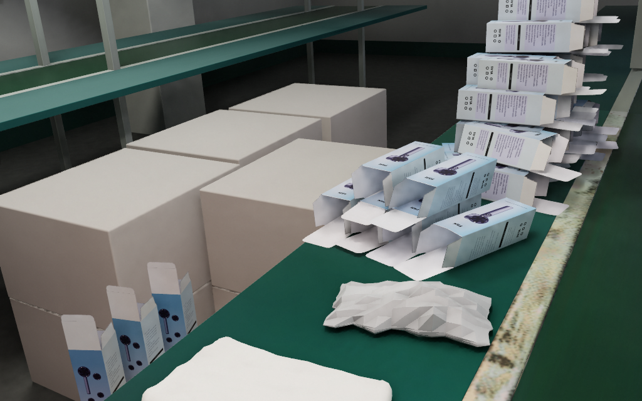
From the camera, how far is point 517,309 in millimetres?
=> 798 mm.
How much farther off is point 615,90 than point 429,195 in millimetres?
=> 981 mm.
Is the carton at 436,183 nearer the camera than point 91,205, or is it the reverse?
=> The carton at 436,183.
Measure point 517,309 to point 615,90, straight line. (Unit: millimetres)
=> 1349 mm.
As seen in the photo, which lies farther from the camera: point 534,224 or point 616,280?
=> Point 534,224.
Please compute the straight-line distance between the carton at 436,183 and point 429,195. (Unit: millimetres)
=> 23 mm.
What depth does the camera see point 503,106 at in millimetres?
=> 1177 mm.
